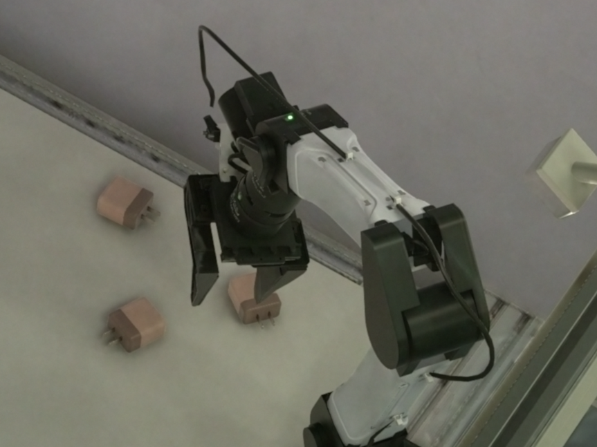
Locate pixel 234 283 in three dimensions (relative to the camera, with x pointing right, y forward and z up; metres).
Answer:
(-0.065, 3.274, -0.061)

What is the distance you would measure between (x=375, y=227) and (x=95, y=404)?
51.0 centimetres

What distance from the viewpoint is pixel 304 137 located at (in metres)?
2.942

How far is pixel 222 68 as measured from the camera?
333.2cm

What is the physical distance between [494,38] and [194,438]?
19.44 inches

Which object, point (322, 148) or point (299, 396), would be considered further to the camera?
point (299, 396)

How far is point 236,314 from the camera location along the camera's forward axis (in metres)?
3.283

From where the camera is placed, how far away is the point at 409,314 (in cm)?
279.5

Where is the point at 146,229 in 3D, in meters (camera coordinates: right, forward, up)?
(-0.156, 3.335, -0.006)

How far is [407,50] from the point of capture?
3.160 m

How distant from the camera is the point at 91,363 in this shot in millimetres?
3222

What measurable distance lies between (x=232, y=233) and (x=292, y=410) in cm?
21.7

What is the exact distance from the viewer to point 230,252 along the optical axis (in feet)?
10.178

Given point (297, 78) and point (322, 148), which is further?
point (297, 78)

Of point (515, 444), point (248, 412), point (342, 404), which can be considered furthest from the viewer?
point (248, 412)

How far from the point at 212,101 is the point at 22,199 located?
0.300 metres

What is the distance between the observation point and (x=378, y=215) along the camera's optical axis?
2816mm
